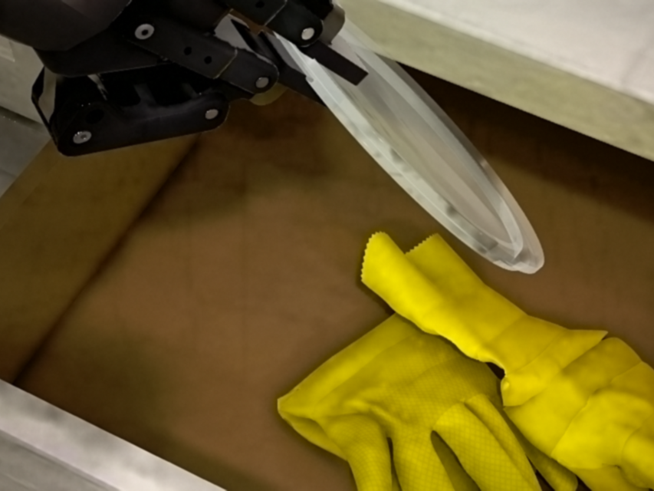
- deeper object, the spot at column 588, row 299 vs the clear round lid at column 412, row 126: The spot at column 588, row 299
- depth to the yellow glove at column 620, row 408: 58.0cm
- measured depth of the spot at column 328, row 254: 70.3cm
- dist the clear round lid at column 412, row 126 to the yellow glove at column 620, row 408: 21.8cm
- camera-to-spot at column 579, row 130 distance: 53.8cm
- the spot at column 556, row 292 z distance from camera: 69.1cm
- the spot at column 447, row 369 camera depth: 60.0cm
